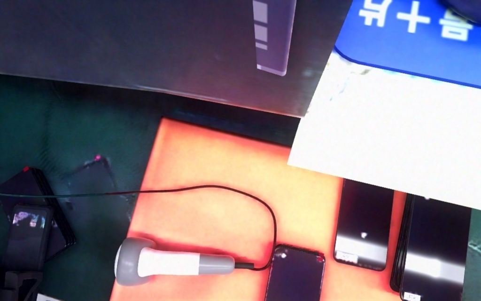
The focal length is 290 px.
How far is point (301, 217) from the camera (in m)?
0.464
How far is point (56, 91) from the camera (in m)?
0.612
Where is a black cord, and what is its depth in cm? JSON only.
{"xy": [22, 195], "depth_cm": 38.3}
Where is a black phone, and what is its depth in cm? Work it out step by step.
Position in the image: (370, 219)
Edge pixels: (337, 221), (390, 228)
Apparent size = √((390 − 337)² + (228 − 221)²) = 53 px
Actual size ≈ 7.7 cm
Distance from the camera = focal length × actual size / apparent size = 290 × 7.7 / 53 = 42.1 cm
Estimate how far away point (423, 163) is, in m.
0.130
